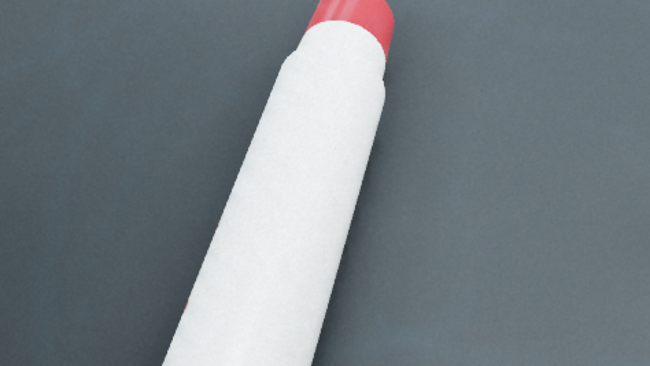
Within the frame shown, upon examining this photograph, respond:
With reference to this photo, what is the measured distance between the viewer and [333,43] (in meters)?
0.15

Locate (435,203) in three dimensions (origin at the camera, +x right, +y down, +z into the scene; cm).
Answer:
(1.6, 0.3, 14.8)

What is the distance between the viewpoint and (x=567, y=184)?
0.15 m

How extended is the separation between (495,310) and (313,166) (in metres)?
0.03

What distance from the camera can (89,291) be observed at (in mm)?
141

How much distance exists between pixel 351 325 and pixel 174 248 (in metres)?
0.03

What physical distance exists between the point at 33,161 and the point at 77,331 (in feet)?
0.12

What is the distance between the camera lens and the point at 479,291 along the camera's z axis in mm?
135

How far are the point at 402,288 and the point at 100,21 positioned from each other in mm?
86

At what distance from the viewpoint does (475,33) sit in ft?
0.59

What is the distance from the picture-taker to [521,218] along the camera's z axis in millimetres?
144

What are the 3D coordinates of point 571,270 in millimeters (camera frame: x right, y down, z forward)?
(34, 12, 136)

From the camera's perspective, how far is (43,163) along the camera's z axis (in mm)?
162

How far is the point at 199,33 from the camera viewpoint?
185 mm

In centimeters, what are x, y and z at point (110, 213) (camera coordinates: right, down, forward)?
(-3.1, 0.4, 15.2)

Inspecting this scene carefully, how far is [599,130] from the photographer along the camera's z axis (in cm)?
15.7
